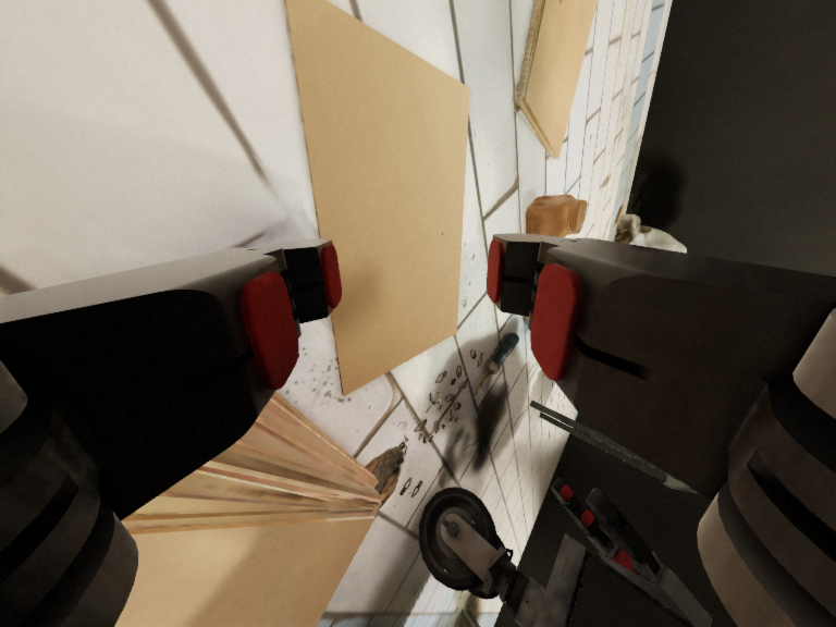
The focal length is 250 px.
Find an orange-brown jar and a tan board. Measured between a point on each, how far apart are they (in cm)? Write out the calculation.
Orange-brown jar: at (552, 210), depth ≈ 47.2 cm
Tan board: at (363, 159), depth ≈ 22.6 cm
Difference across the image ≈ 30.5 cm
Depth difference = 47.2 - 22.6 = 24.6 cm
Total distance = sqrt(difference across the image^2 + depth difference^2) = sqrt(30.5^2 + 24.6^2) = 39.2 cm
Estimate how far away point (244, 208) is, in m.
0.175
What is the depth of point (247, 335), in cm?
6.6
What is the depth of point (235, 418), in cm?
6.4
